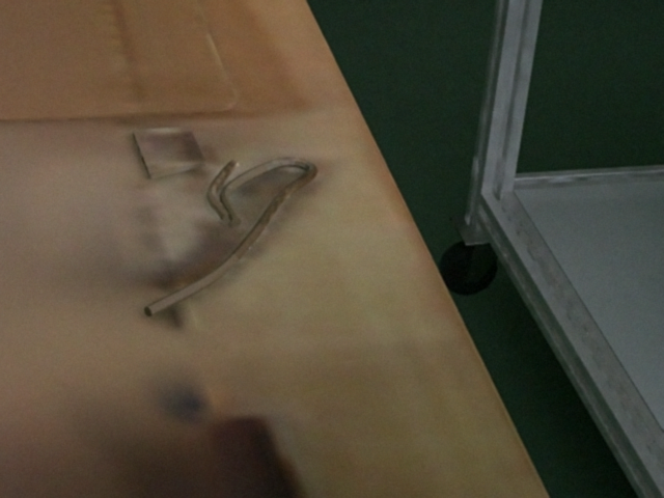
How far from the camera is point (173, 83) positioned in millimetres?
1284

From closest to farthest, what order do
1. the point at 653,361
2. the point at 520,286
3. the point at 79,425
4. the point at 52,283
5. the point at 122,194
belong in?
the point at 79,425 → the point at 52,283 → the point at 122,194 → the point at 653,361 → the point at 520,286

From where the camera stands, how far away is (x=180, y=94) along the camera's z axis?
4.175 feet

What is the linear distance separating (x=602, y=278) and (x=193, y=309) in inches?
49.12

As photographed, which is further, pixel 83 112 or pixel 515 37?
pixel 515 37

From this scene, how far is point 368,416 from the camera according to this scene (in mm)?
1018

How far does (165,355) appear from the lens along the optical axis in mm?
1047

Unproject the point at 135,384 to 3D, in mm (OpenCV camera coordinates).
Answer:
(-97, 67, 1024)

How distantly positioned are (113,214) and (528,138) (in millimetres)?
1732

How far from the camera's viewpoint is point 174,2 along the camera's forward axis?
1.379m

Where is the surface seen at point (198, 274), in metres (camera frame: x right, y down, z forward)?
(-0.071, 0.014, 1.111)

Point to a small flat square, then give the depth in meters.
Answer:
(156,153), 1.209 meters

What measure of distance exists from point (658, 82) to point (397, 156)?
0.473m

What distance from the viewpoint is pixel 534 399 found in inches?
91.69

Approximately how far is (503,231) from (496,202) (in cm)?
6.0

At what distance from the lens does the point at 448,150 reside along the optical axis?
2.789m

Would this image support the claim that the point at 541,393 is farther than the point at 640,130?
No

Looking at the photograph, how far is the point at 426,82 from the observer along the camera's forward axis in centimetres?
295.0
